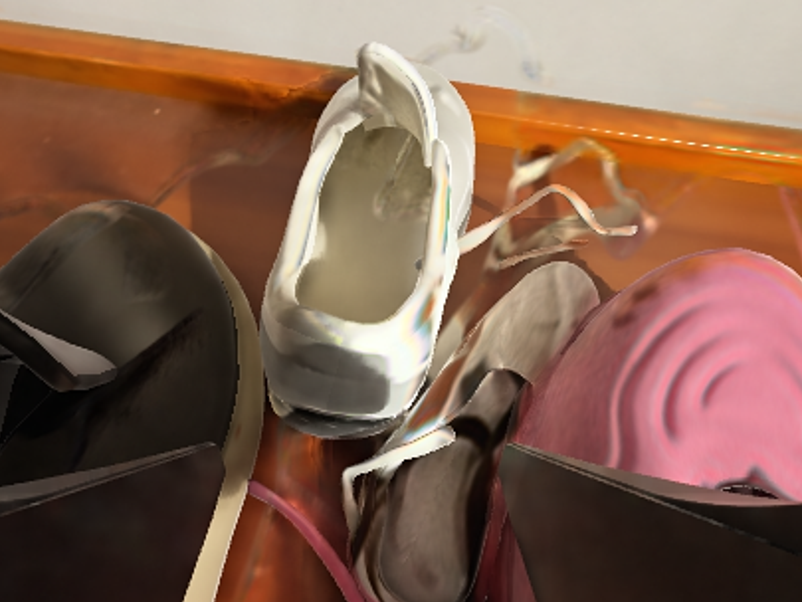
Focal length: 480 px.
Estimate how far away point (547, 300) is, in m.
0.208
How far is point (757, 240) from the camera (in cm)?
27.7
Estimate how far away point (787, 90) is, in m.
0.328
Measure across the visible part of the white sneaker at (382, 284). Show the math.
Physical span ≈ 13.5 cm
Endpoints: (279, 417), (473, 170)
Span in pixels = √((473 − 279)² + (417 − 170)²) = 314 px
